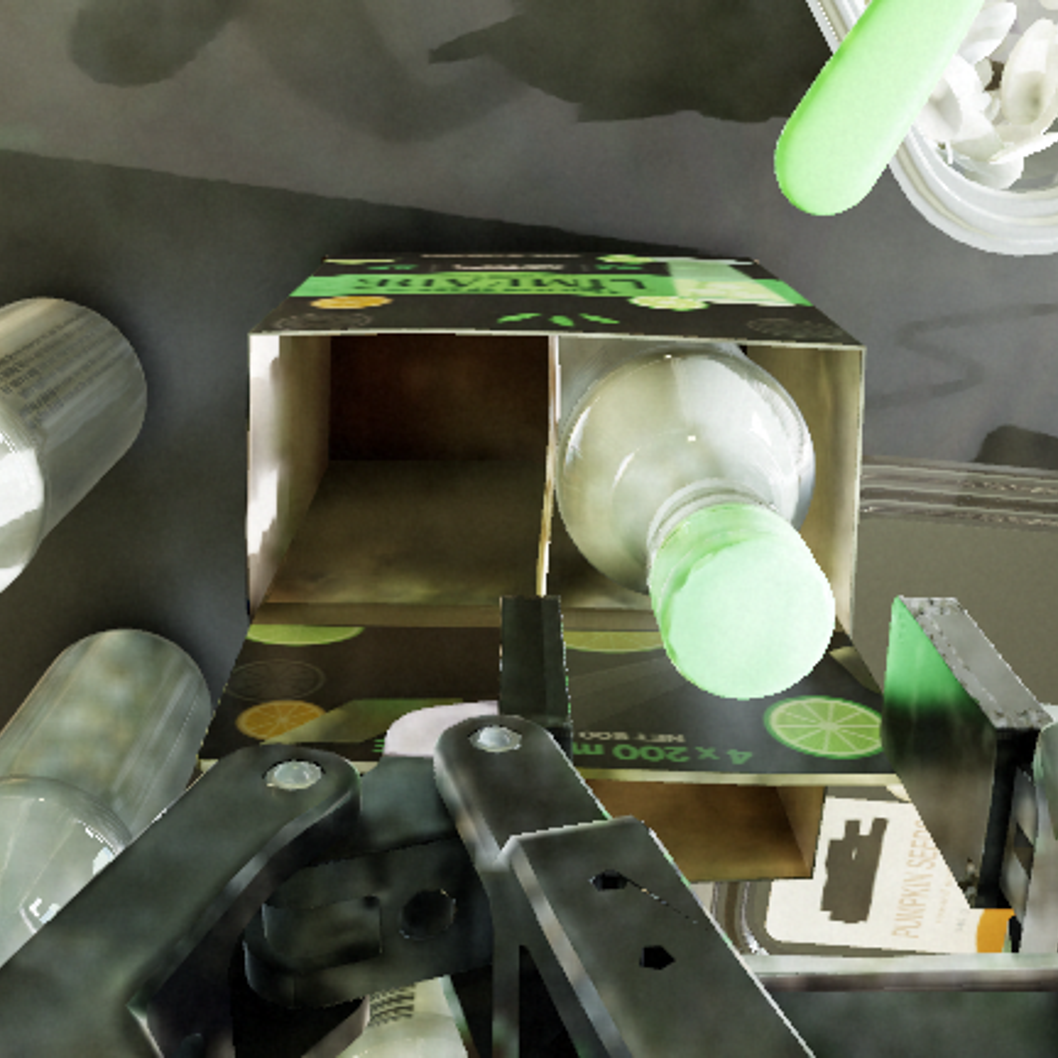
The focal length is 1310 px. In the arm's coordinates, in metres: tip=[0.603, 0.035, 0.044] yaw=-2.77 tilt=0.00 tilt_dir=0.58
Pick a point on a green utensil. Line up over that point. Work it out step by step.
Green utensil: pixel (897, 77)
Spot straight below the gripper: (698, 606)
Error right in the image: about 0.047 m
Error up in the image: about 0.072 m
Image right, in the arm's axes = (cos(yaw), sin(yaw)) = (cos(-2.77), sin(-2.77)) = (-0.932, -0.363)
Image up, in the arm's axes = (-sin(yaw), cos(yaw)) = (0.363, -0.932)
Move = error right * image right + error up * image up = 0.047 * (-0.932, -0.363) + 0.072 * (0.363, -0.932) = (-0.018, -0.084) m
New position = tip + move = (0.603, 0.035) + (-0.018, -0.084) = (0.585, -0.049) m
Length of the move = sqrt((-0.018)^2 + (-0.084)^2) = 0.086 m
Lined up before moving (within 0.02 m)? 0.086 >= 0.02, so no
